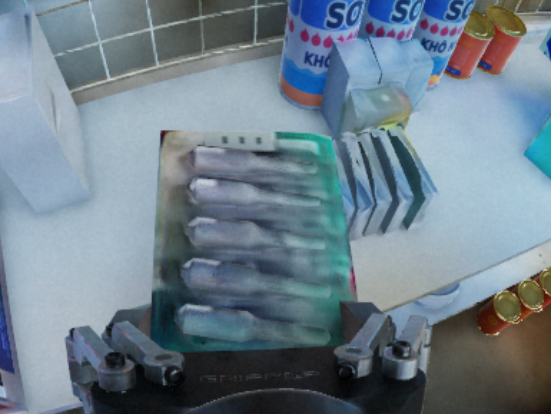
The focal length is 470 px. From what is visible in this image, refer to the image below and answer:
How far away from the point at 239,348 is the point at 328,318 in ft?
0.135

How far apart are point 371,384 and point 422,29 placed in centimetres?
41.4

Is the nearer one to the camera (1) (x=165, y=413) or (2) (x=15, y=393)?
(1) (x=165, y=413)

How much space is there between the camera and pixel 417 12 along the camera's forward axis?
0.397 m

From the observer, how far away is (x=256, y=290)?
20.5 cm

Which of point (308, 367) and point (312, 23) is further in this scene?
point (312, 23)

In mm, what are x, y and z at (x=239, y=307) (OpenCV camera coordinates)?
(-16, 44, 204)

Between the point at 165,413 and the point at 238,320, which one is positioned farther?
the point at 238,320

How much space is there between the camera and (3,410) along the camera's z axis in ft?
0.901

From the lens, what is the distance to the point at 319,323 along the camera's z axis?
0.201 meters

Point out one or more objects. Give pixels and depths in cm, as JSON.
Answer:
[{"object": "blue-grey case", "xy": [342, 66], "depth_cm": 39.3}, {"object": "white carton", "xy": [19, 108], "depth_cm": 28.1}]

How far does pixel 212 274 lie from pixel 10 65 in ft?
0.738

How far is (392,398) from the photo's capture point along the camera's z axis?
0.110 metres

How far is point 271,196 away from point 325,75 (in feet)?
0.773

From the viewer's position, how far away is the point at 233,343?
0.195 m

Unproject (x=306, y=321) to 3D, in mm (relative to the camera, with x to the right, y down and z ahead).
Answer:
(14, 50, 201)

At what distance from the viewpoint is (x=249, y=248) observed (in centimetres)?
21.9

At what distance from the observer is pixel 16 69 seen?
11.31 inches
